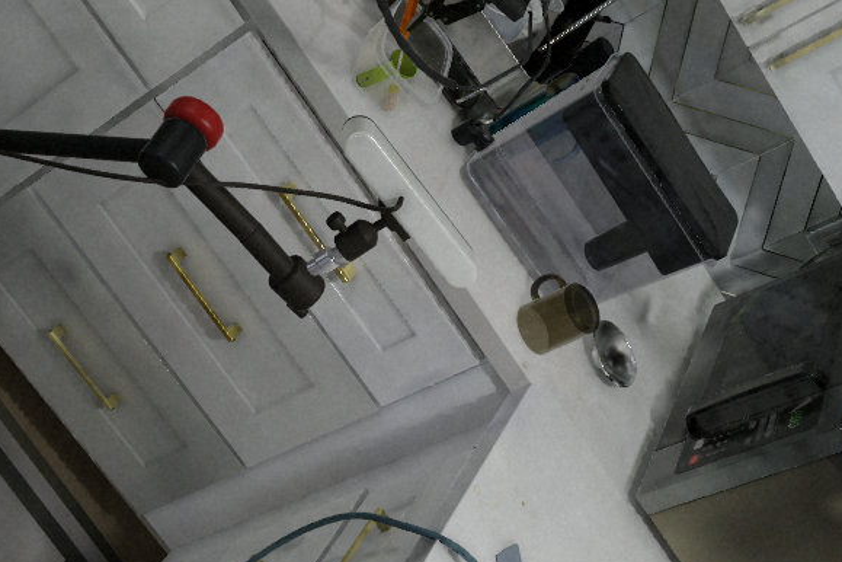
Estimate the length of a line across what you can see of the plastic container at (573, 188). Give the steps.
Real size ≈ 27.7 cm
Edges: (536, 107), (623, 295)
Size in pixels = √((623 − 536)² + (295 − 107)²) = 207 px
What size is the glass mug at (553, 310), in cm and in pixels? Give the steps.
Real size ≈ 10.8 cm
Edges: (517, 327), (591, 293)
Size in pixels = √((591 − 517)² + (327 − 293)²) = 81 px
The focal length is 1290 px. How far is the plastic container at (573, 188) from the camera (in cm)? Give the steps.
Distance from the camera = focal length × real size / size in pixels = 1290 × 27.7 / 207 = 172.6 cm
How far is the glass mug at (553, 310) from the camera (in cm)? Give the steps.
Distance from the camera = focal length × real size / size in pixels = 1290 × 10.8 / 81 = 172.0 cm
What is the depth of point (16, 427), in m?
2.13
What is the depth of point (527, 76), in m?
1.72
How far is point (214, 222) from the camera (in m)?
1.76
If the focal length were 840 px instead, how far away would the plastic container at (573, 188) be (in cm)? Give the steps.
Distance from the camera = focal length × real size / size in pixels = 840 × 27.7 / 207 = 112.4 cm
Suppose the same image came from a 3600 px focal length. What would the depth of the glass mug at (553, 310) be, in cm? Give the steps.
Distance from the camera = focal length × real size / size in pixels = 3600 × 10.8 / 81 = 480.0 cm
